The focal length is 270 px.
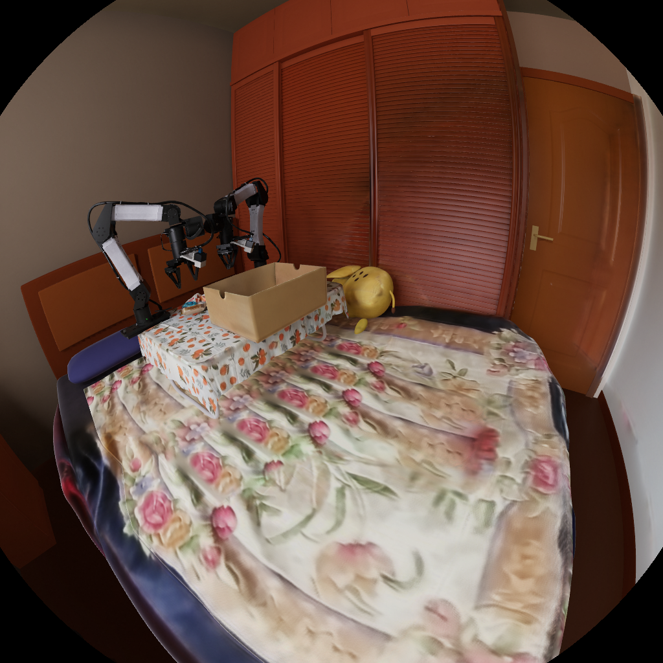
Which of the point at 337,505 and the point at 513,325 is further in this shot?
the point at 513,325

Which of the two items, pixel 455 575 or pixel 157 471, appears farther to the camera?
pixel 157 471

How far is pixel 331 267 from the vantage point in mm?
1637

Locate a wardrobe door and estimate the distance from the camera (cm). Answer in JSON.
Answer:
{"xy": [465, 232], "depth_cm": 109.3}

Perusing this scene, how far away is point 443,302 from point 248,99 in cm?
190.4

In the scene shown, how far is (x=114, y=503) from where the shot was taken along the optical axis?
46.0cm

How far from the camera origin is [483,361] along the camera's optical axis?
96.2 centimetres

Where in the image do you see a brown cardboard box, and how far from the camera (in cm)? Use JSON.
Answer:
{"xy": [256, 298], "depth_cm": 65.1}

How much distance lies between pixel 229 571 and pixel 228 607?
0.273 feet

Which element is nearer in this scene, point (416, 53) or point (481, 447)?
point (481, 447)

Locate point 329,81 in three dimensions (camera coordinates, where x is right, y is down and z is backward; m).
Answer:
(-0.013, -1.445, -1.105)

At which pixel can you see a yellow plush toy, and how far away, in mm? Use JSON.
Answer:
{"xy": [364, 293], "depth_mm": 1190}

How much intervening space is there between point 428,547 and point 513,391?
25.04 inches

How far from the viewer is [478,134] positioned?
0.856 metres

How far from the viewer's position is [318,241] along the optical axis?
1.617 m

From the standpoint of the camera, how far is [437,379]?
93.8 cm

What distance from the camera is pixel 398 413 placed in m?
0.811

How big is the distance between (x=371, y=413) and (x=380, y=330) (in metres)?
0.516

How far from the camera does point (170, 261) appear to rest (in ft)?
2.547

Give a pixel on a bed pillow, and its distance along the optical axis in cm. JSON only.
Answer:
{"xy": [89, 357], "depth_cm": 95.7}

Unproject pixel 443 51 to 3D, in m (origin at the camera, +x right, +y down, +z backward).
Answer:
(0.526, -1.318, -0.712)
